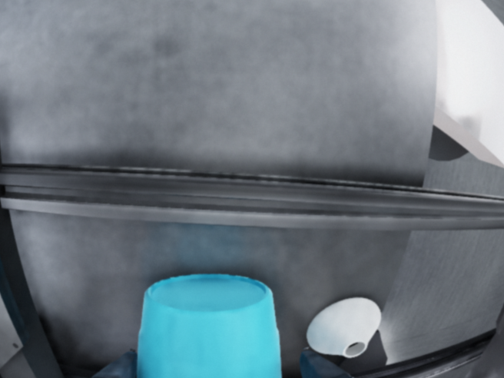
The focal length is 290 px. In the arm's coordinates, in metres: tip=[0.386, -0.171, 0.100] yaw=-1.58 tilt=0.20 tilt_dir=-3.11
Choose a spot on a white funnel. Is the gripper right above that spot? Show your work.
White funnel: pixel (326, 325)
Going straight down, the gripper lands at: (217, 312)
Offset right in the image ≈ 0.069 m
Offset up in the image ≈ -0.014 m
Image right, in the arm's axes = (cos(yaw), sin(yaw)) = (cos(-1.58), sin(-1.58)) = (-0.009, -1.000)
Image up, in the arm's axes = (-sin(yaw), cos(yaw)) = (1.000, -0.009)
Move = offset right * image right + offset up * image up = 0.069 * (-0.009, -1.000) + (-0.014) * (1.000, -0.009) = (-0.015, -0.069) m
Goal = tip + move = (0.386, -0.171) + (-0.015, -0.069) = (0.371, -0.240) m
Distance to move = sqrt((-0.015)^2 + (-0.069)^2) = 0.071 m
Lined up (within 0.02 m)? 0.071 >= 0.02, so no
